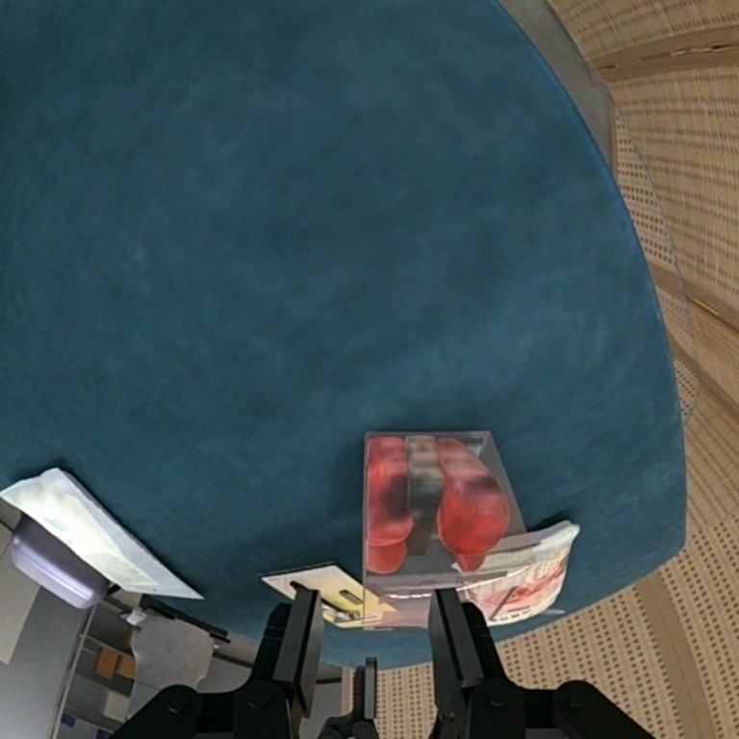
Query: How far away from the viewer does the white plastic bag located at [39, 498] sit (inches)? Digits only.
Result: 10.2
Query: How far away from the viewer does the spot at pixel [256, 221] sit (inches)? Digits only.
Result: 6.3
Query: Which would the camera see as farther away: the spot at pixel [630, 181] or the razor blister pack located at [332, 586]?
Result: spot at pixel [630, 181]
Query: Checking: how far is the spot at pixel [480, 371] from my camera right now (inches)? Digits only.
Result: 8.1
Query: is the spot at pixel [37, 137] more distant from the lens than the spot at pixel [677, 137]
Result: no
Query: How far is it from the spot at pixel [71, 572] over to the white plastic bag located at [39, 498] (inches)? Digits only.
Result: 12.3
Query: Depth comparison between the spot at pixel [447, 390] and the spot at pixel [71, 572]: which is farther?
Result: spot at pixel [71, 572]
